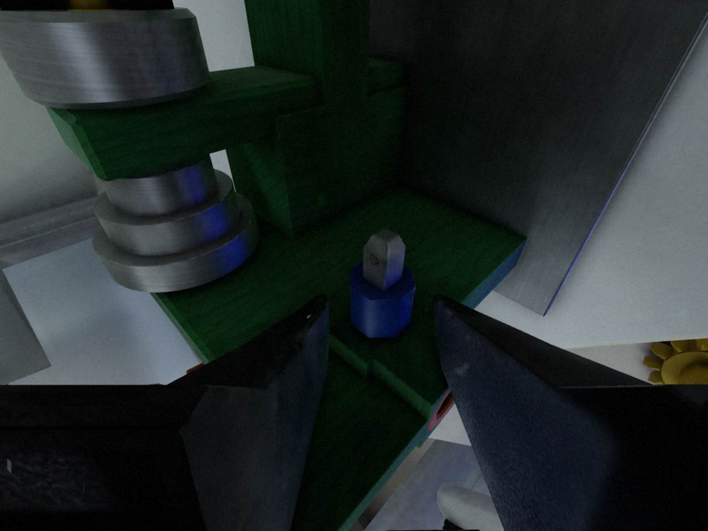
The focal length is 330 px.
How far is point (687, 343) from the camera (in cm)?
18.4
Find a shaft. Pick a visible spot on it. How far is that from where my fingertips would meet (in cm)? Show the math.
Where the fingertips would meet: at (380, 309), depth ≈ 10.9 cm
Shaft: at (385, 301), depth ≈ 9.7 cm
Forward = object depth − fingertip depth = 9.7 − 10.9 = -1.2 cm
Right of the fingertips ≈ 0.1 cm
Down from the fingertips ≈ -0.4 cm
Total distance = √(forward² + right² + down²) = √((-1.2)² + 0.1² + (-0.4)²) = 1.3 cm
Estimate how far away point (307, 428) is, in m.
0.077
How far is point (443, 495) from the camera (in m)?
0.473
